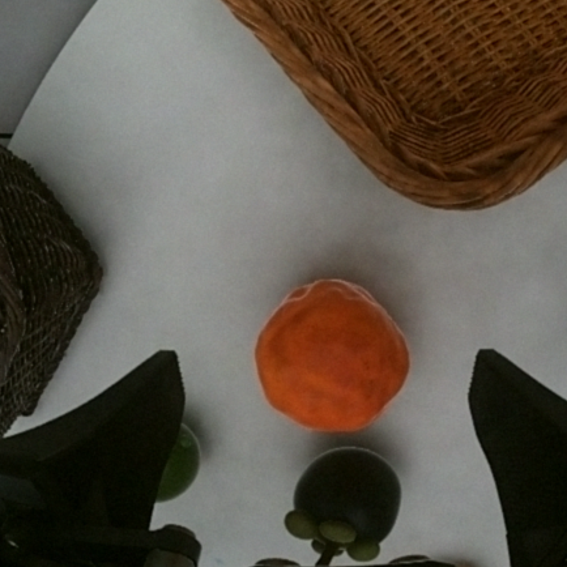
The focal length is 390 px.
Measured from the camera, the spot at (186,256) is 243 mm away.
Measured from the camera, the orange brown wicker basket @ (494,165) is 114 mm away.
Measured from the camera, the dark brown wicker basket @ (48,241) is 221 mm away.
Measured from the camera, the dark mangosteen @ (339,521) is 170 mm away.
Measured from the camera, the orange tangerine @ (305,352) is 158 mm away.
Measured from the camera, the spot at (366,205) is 201 mm away.
